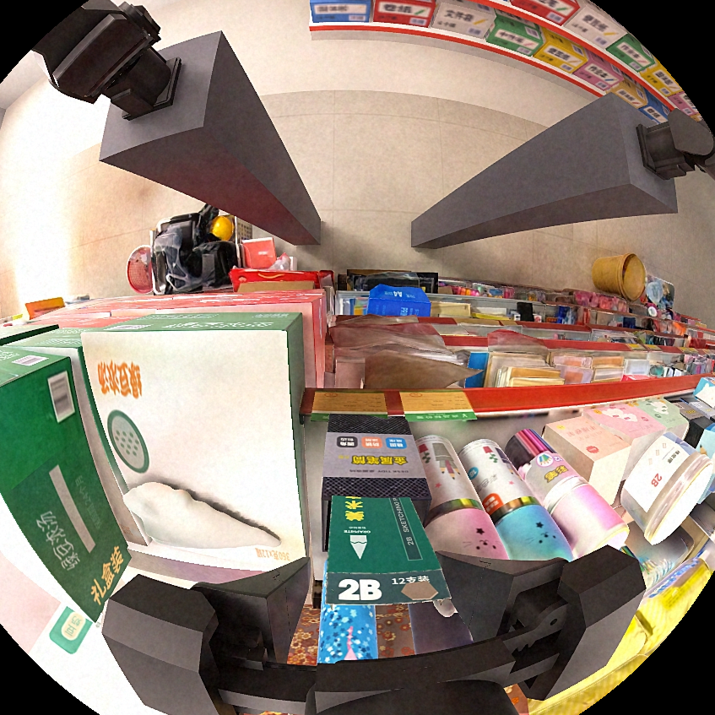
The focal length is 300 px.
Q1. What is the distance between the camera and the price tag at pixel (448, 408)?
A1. 28.3cm

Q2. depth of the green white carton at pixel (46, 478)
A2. 14.6cm

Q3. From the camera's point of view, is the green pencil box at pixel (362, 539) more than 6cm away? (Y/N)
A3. Y

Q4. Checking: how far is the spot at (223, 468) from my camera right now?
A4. 22.8cm

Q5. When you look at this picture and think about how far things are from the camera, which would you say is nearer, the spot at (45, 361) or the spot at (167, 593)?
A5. the spot at (167, 593)

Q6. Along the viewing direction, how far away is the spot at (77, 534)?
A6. 16.9cm

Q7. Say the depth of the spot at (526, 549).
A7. 15.3cm

